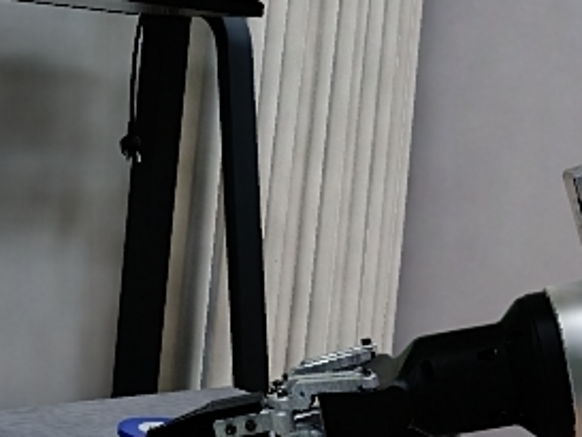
Q: Depth of the surface at (163, 195) from the viewer in feet? Number only.
A: 5.3
Q: What's the camera depth reading for the surface at (163, 101) in feet? Number only.
A: 5.3
Q: For this image, determine the depth of the surface at (401, 84). (in feet) Number only.
A: 6.3
